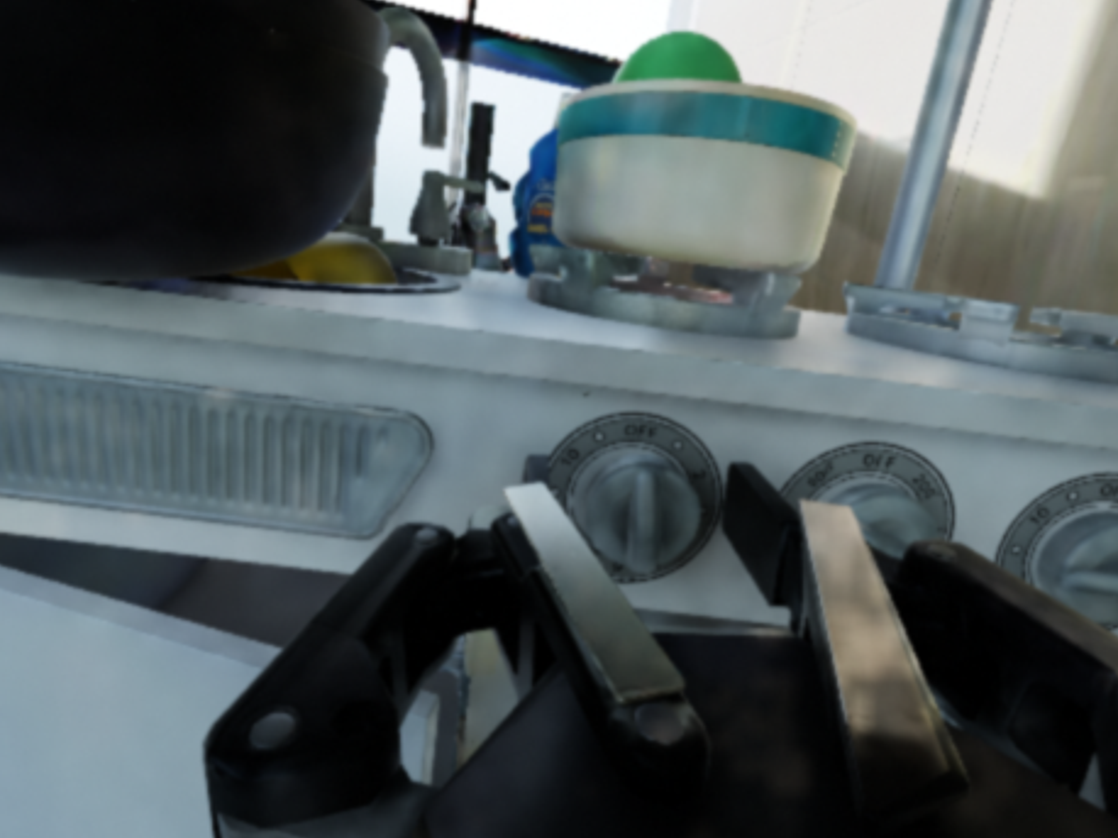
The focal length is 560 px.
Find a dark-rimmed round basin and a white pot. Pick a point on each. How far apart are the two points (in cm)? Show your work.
Dark-rimmed round basin: at (416, 279), depth ≈ 32.1 cm
White pot: at (738, 191), depth ≈ 19.9 cm
Offset across the image ≈ 13.8 cm
Depth offset = 32.1 − 19.9 = 12.2 cm
Total distance = √(offset across the image² + depth offset²) = √(13.8² + 12.2²) = 18.4 cm
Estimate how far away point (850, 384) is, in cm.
16.5
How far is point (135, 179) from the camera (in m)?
0.128
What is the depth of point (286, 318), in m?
0.163
